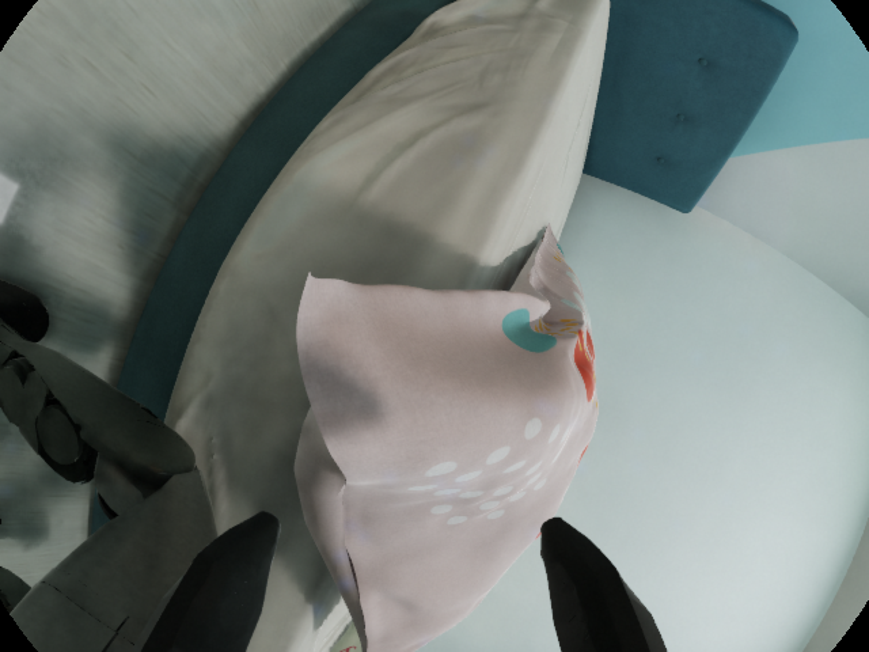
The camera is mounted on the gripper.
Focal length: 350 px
> What's the move from fingertips to point (348, 412), per gripper axis?
A) left 1.8 cm; up 2.7 cm; forward 2.5 cm B) left 1.8 cm; down 2.7 cm; forward 2.5 cm
A)
> Where does the pink pillow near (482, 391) sit, left or right, with respect to the gripper?
A) right B) left
A)
> How should I move — left/right, up/down — so the gripper aims at point (352, 364)?
A) left 1.7 cm; down 4.0 cm B) left 1.7 cm; up 4.0 cm
B)
> Would the jaws have to travel up or down in the wrist-cam image to be aimed directly at the pink pillow?
A) down B) up
B)
